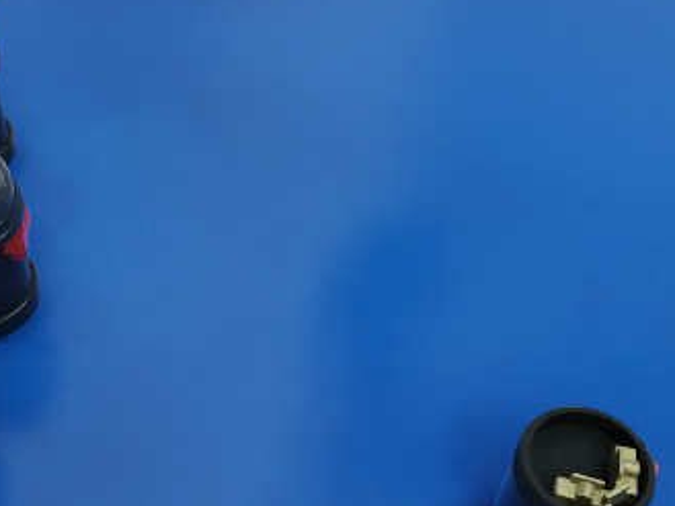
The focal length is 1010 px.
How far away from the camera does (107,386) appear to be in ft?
1.081

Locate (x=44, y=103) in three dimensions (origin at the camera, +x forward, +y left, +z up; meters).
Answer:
(0.420, 0.124, 0.064)

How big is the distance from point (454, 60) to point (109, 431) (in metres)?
0.237

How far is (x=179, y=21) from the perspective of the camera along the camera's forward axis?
465mm

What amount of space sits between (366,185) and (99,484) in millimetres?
162

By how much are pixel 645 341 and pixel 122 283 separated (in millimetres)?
184

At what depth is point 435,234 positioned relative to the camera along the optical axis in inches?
15.26

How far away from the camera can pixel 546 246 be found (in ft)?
1.273

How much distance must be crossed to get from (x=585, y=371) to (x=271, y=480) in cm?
11.5

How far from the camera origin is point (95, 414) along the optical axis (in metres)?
0.322

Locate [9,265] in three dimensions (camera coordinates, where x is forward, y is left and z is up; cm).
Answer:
(32.2, 10.7, -0.4)

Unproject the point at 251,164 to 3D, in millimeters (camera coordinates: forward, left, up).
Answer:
(405, 35, 35)

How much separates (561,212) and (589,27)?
0.409 feet

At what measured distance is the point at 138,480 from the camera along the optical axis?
0.308m

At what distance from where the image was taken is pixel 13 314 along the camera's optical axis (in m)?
0.334

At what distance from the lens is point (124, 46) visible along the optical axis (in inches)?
17.71

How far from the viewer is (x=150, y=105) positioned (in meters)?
0.424

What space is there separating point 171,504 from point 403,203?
6.06 inches
